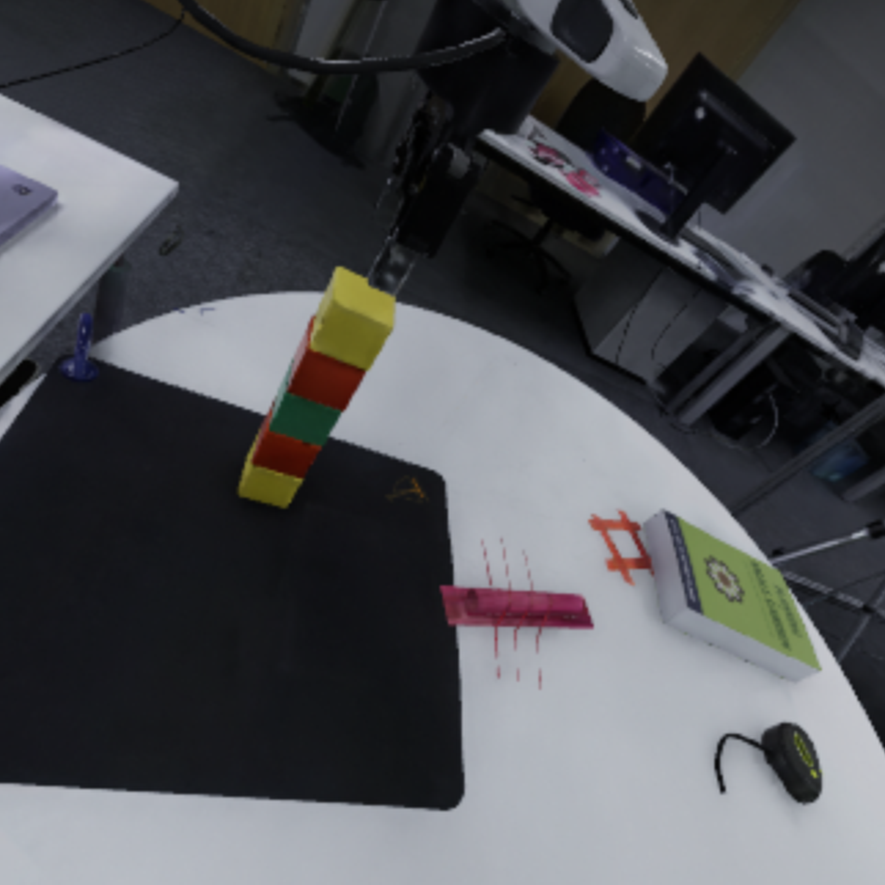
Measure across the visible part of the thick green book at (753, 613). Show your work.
Physical size ≈ 27.2 cm
Endpoints: (651, 559), (813, 645)
Size in pixels = √((813 − 651)² + (645 − 559)²) = 183 px
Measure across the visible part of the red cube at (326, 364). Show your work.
Physical size ≈ 5.8 cm
Endpoints: (296, 351), (362, 381)
Size in pixels = √((362 − 296)² + (381 − 351)²) = 72 px
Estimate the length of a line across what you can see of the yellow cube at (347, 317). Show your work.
Physical size ≈ 6.0 cm
Endpoints: (318, 304), (387, 335)
Size in pixels = √((387 − 318)² + (335 − 304)²) = 76 px
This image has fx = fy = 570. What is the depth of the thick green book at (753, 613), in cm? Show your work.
Distance from the camera = focal length × physical size ÷ size in pixels = 570 × 27.2 ÷ 183 = 84.7 cm
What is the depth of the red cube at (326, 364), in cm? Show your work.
Distance from the camera = focal length × physical size ÷ size in pixels = 570 × 5.8 ÷ 72 = 45.9 cm
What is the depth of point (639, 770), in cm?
59.2
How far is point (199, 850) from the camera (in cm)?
37.2
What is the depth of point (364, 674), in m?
0.504
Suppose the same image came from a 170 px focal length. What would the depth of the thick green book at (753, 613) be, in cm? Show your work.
Distance from the camera = focal length × physical size ÷ size in pixels = 170 × 27.2 ÷ 183 = 25.3 cm
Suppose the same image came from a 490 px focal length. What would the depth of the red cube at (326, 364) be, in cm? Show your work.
Distance from the camera = focal length × physical size ÷ size in pixels = 490 × 5.8 ÷ 72 = 39.5 cm
